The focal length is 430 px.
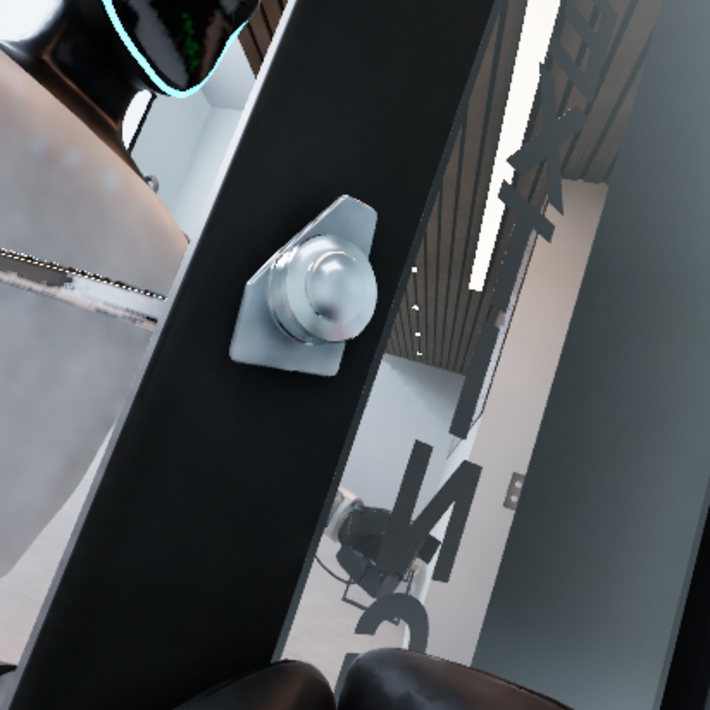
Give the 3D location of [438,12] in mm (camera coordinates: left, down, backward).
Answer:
(-13, -55, -78)

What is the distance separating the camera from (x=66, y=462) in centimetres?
26.3

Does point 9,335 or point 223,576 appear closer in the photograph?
point 223,576

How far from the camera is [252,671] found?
0.179 ft

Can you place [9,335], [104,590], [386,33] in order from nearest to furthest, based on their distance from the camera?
[104,590] < [386,33] < [9,335]

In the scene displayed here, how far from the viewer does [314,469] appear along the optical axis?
0.06 meters

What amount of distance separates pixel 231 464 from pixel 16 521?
0.28m

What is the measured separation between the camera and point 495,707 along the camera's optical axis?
45 millimetres

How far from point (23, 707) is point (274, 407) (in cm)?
4.5

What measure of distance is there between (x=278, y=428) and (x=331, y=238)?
0.03m

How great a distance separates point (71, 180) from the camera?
0.748ft

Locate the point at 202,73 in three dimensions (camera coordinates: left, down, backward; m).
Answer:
(0.109, -0.190, -0.311)

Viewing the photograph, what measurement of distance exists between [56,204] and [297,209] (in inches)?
8.71

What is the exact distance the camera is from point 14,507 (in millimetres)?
237

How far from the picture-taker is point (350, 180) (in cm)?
6.7

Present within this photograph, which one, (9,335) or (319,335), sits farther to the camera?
(9,335)

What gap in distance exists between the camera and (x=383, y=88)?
0.07 meters

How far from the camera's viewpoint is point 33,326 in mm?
215

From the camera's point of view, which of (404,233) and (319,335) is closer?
(319,335)

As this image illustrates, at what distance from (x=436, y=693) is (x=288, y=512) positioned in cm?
2.9

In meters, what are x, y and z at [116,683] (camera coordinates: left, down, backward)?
(0.030, 0.040, -0.046)

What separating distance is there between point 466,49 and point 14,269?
3.26 inches

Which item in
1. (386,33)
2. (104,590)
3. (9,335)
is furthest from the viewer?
(9,335)
